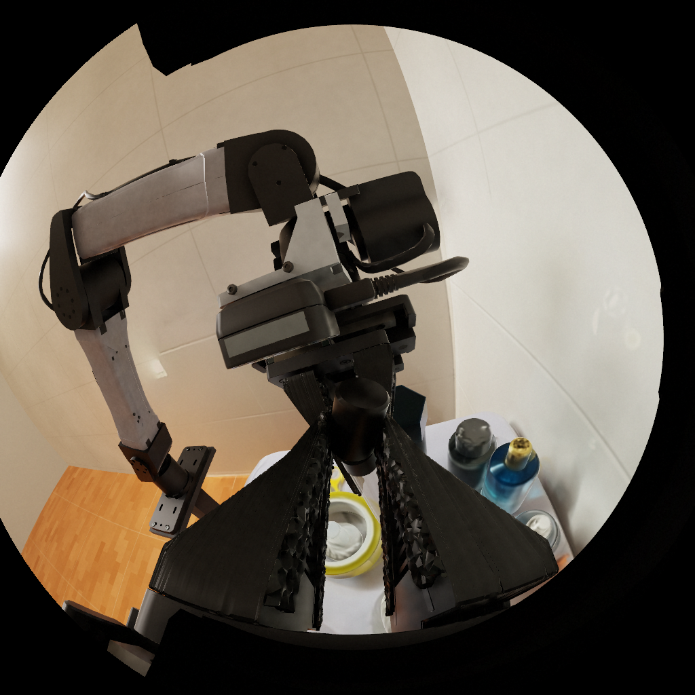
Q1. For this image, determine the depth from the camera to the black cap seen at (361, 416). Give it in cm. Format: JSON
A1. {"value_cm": 7.8}

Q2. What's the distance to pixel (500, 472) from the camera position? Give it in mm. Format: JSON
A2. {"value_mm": 222}

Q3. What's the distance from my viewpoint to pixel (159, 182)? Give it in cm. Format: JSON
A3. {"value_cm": 14.5}

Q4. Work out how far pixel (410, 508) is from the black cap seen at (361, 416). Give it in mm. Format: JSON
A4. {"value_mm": 36}

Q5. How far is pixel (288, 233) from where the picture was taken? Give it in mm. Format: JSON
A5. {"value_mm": 194}

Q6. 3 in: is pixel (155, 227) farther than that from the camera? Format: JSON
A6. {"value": true}

